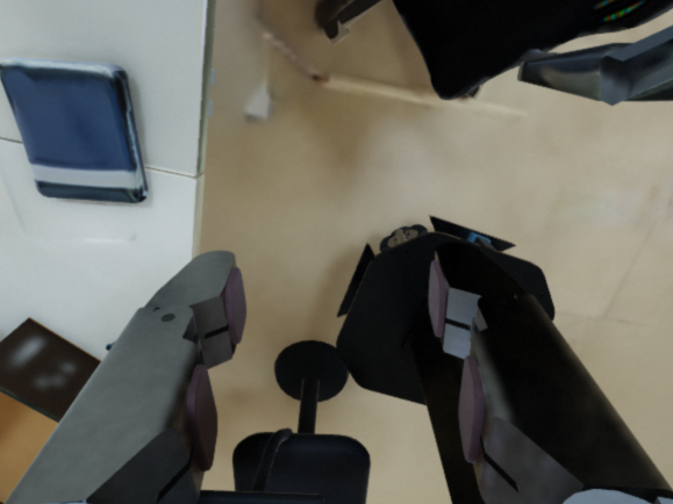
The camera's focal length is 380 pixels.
**Is the spot at (15, 86) less than 30 in from the camera? Reply YES or NO.**
YES

**Which is closer to the camera if you compare the spot at (77, 365) and the navy blue wallet at pixel (57, 129)?**
The navy blue wallet at pixel (57, 129)

**From the camera, how far is the spot at (396, 351)? Answer in inches.**
41.9 in

